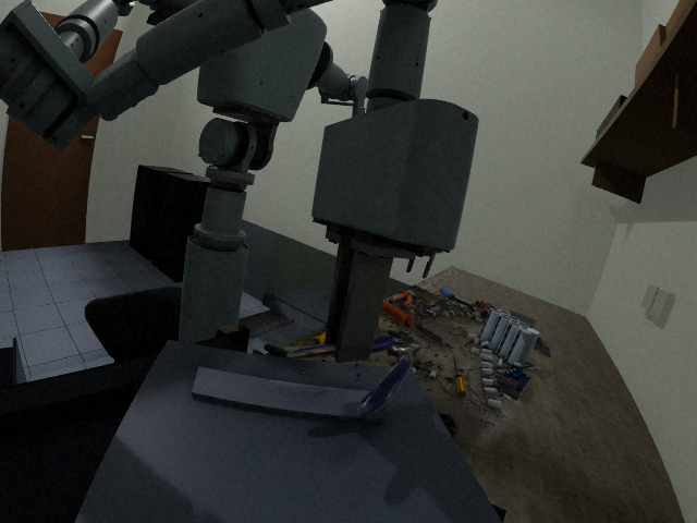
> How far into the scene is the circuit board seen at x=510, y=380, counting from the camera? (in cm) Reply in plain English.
About 56.4 cm from the camera.
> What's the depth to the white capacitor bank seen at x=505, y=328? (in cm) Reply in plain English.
About 74.7 cm from the camera.
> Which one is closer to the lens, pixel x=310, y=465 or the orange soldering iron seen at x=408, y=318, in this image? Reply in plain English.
Closer: pixel x=310, y=465
